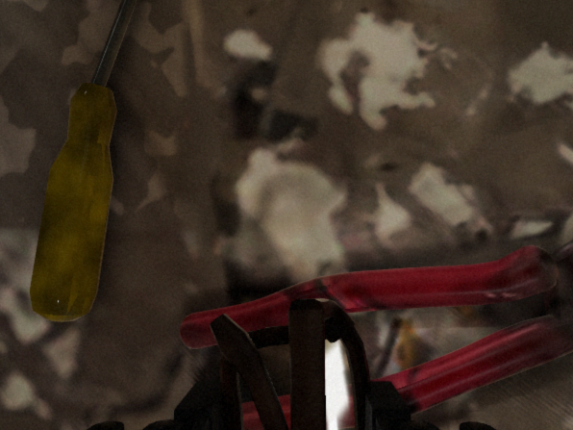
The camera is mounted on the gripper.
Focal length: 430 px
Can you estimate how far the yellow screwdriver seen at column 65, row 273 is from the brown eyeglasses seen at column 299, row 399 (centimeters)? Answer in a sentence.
The vector from the brown eyeglasses seen at column 299, row 399 to the yellow screwdriver seen at column 65, row 273 has a length of 12.7 centimeters.
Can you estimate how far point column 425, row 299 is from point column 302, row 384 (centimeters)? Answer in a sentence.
The vector from point column 302, row 384 to point column 425, row 299 has a length of 8.1 centimeters.
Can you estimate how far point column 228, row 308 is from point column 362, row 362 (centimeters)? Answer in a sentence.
The vector from point column 362, row 362 to point column 228, row 308 has a length of 8.3 centimeters.
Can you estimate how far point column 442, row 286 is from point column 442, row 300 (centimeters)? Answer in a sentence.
The vector from point column 442, row 300 to point column 442, row 286 has a length of 0.5 centimeters.
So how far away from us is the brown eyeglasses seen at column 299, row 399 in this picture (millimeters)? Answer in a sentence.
Along the camera's viewing axis, the brown eyeglasses seen at column 299, row 399 is 81 millimeters out.
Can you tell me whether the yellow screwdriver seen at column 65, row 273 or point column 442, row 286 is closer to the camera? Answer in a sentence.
Of the yellow screwdriver seen at column 65, row 273 and point column 442, row 286, the one in front from the camera's view is point column 442, row 286.
